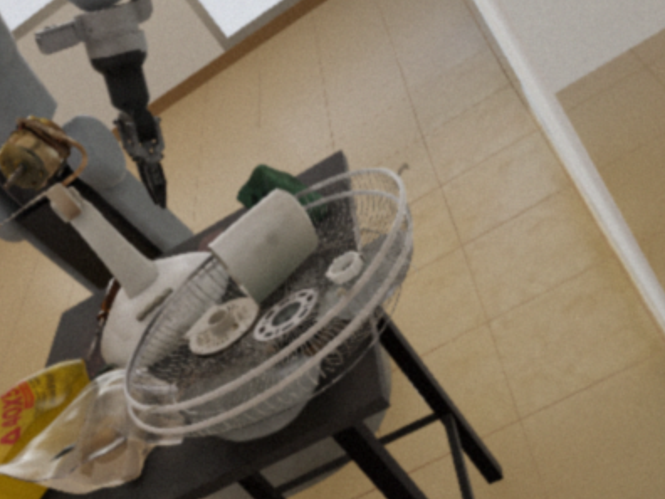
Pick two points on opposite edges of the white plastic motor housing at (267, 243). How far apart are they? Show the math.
Real size ≈ 9.5 cm
Opposite edges: (243, 215), (292, 272)
Size in the image = √((292 - 243)² + (272 - 215)²) = 75 px
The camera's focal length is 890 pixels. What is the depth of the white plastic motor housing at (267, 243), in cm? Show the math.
Depth = focal length · real size / size in the image = 890 · 9.5 / 75 = 112.7 cm
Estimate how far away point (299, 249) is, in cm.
112.7
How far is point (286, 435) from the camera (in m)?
0.997
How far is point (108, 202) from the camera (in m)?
1.677
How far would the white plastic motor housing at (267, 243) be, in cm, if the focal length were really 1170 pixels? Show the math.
Depth = focal length · real size / size in the image = 1170 · 9.5 / 75 = 148.2 cm
